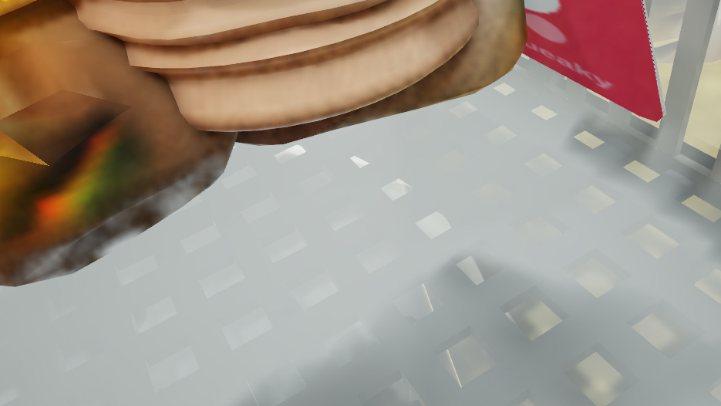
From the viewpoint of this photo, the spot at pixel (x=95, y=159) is 8.8 cm away.
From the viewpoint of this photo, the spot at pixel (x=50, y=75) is 8.8 cm away.
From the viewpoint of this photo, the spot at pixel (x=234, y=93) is 9.3 cm away.
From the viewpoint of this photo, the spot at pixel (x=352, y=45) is 9.1 cm away.
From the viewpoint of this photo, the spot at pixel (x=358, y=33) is 8.7 cm away.
